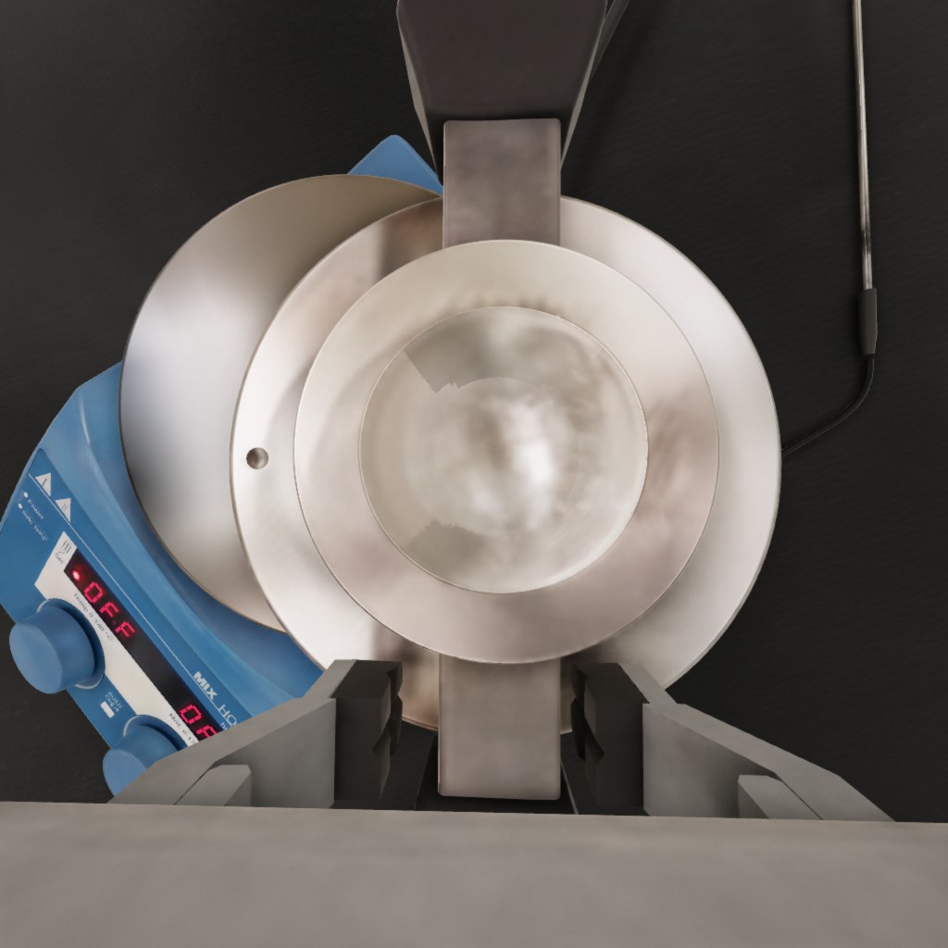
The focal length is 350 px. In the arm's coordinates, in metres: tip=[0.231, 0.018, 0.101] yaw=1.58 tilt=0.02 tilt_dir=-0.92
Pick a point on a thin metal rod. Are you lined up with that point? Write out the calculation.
Thin metal rod: at (867, 316)
Going straight down, the gripper lands at: (486, 672)
Error right in the picture ≈ 0.187 m
Error up in the picture ≈ 0.130 m
Picture right, in the arm's axes = (cos(yaw), sin(yaw)) = (cos(1.58), sin(1.58)) = (-0.009, 1.000)
Picture up, in the arm's axes = (-sin(yaw), cos(yaw)) = (-1.000, -0.009)
Move = error right × picture right + error up × picture up = 0.187 × (-0.009, 1.000) + 0.130 × (-1.000, -0.009) = (-0.132, 0.186) m
New position = tip + move = (0.231, 0.018) + (-0.132, 0.186) = (0.099, 0.204) m
Distance to move = √((-0.132)² + 0.186²) = 0.228 m
Lined up (within 0.02 m)? 0.228 ≥ 0.02, so no
